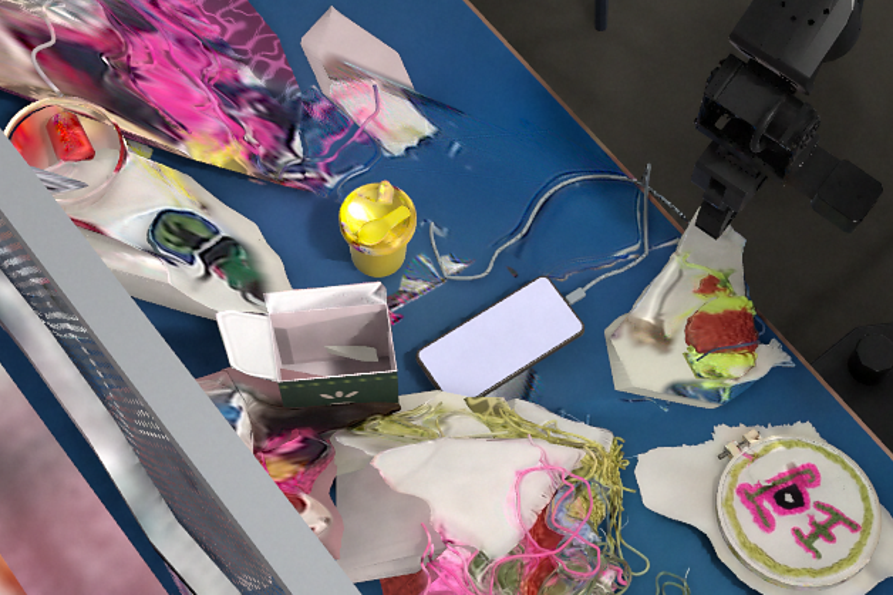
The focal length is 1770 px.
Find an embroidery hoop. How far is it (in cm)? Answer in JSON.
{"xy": [804, 533], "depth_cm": 164.7}
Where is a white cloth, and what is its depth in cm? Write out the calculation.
Location: (462, 503)
Edges: (337, 496), (585, 454)
Size in the image = sqrt((585 - 337)^2 + (496 - 454)^2) = 252 px
True size ≈ 23.6 cm
Distance = focal length * true size / size in the image = 1770 * 23.6 / 252 = 165.8 cm
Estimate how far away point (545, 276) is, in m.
1.751
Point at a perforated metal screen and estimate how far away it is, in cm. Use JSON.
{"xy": [150, 376], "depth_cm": 103.7}
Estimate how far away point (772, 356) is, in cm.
175.7
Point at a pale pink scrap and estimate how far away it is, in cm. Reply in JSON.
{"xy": [340, 46], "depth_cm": 189.9}
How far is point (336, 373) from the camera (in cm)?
172.9
